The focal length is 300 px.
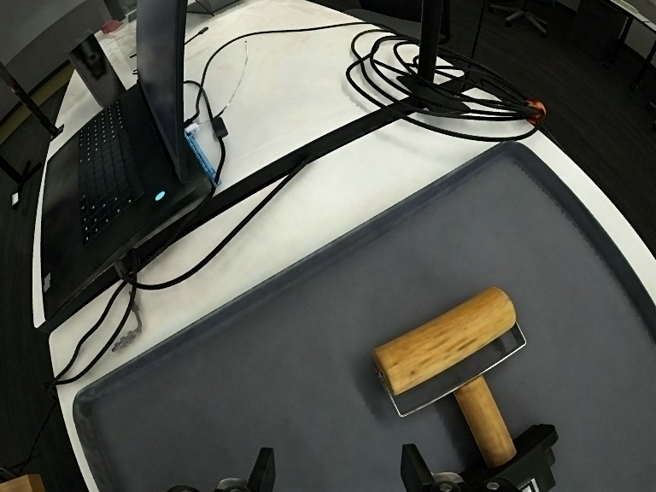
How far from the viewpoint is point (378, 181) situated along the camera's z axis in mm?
331

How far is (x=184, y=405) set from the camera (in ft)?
0.77

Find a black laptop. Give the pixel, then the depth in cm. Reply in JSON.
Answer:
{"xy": [87, 190], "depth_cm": 33.3}

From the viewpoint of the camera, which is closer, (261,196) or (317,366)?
(317,366)

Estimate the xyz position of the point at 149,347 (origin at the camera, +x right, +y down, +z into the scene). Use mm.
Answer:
(-189, 107, 267)

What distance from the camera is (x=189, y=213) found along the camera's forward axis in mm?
318

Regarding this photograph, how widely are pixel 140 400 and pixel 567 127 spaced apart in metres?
2.08

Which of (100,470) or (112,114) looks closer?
(100,470)

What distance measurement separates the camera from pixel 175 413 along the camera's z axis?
0.754ft

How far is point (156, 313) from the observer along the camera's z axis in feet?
0.93

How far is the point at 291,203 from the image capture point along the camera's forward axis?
329 millimetres

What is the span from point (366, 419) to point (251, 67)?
0.54 meters

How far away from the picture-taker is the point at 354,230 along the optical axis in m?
0.27

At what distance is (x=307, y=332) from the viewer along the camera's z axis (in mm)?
260

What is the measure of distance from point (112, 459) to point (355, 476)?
25.7cm

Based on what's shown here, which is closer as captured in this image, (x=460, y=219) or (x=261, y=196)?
(x=460, y=219)

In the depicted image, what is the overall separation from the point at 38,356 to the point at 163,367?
5.097 ft

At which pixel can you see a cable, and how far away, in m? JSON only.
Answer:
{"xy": [88, 367], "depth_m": 0.245}

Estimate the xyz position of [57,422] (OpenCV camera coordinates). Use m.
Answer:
(-1.235, 0.806, 0.807)
